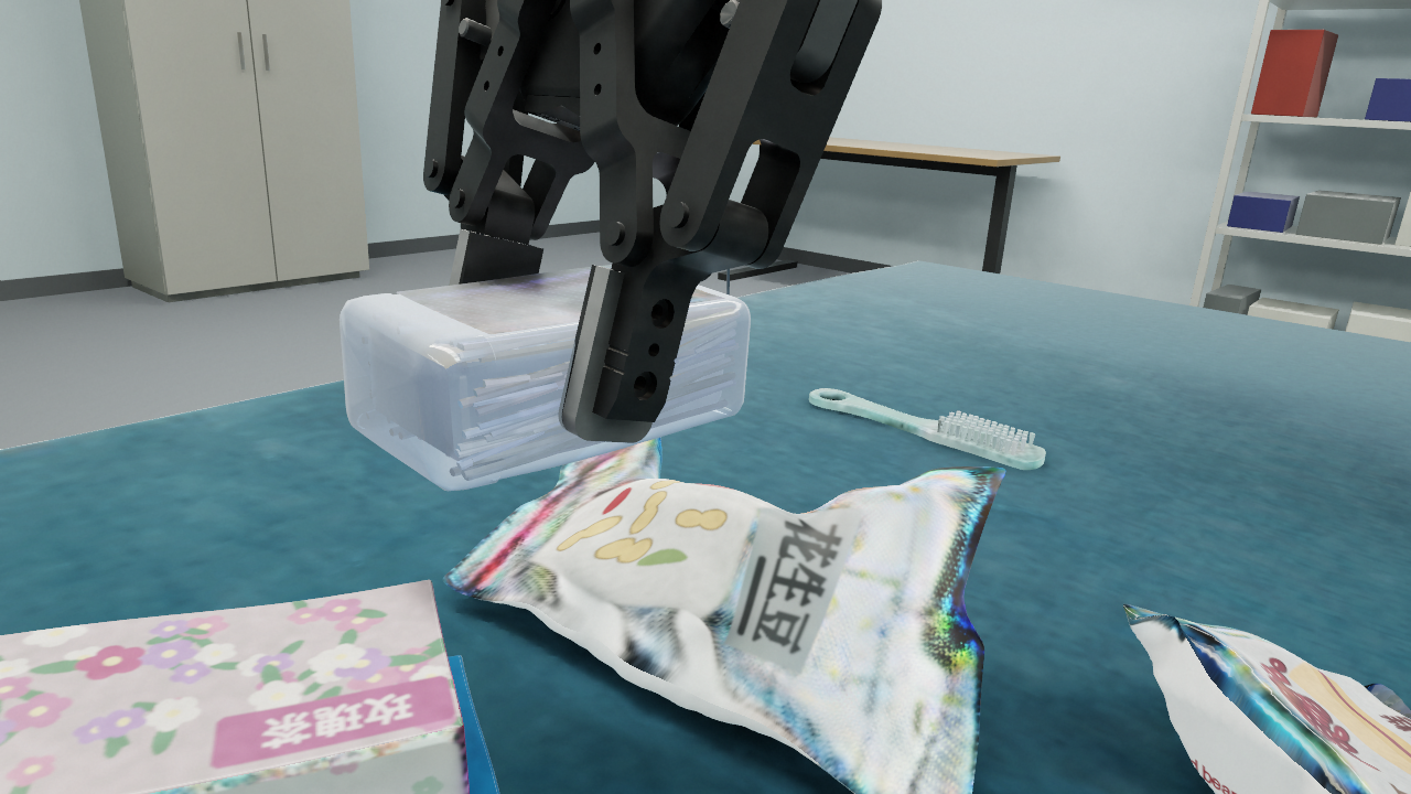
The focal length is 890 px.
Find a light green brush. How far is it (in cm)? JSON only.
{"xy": [1006, 452], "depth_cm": 53.1}
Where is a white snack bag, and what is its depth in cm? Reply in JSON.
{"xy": [794, 622], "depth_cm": 27.8}
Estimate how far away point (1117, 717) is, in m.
0.313
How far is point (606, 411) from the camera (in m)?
0.191
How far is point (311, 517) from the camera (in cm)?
42.3
